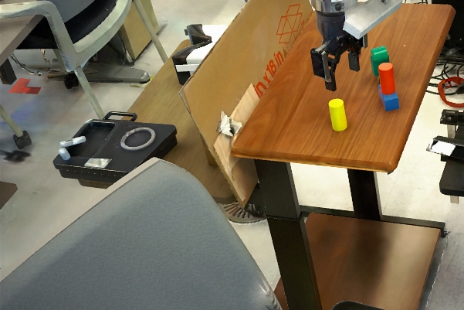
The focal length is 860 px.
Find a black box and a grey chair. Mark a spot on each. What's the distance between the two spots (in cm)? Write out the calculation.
Black box: pixel (110, 151), depth ≈ 197.3 cm
Grey chair: pixel (74, 11), depth ≈ 279.8 cm
Gap in the image plane ≈ 53.5 cm
Depth gap = 279.8 − 197.3 = 82.5 cm
Straight-line distance = √(gap in the image plane² + depth gap²) = √(53.5² + 82.5²) = 98.3 cm
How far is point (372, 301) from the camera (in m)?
2.289
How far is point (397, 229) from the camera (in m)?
2.482
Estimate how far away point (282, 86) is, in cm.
189.9
